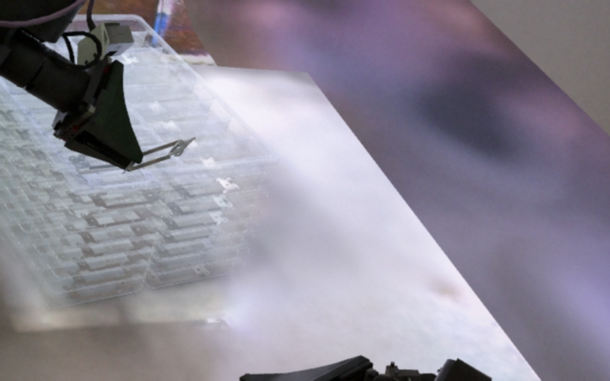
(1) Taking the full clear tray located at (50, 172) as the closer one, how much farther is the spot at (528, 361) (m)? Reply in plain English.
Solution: Around 1.6 m deeper.
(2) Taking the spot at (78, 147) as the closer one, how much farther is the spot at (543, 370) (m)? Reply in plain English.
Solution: Around 1.7 m deeper.
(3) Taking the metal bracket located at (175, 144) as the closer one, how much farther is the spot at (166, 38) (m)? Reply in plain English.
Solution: Around 1.7 m deeper.
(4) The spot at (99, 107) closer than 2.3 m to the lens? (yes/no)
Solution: yes
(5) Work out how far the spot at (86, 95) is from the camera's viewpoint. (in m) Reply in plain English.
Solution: Maybe 1.3 m.
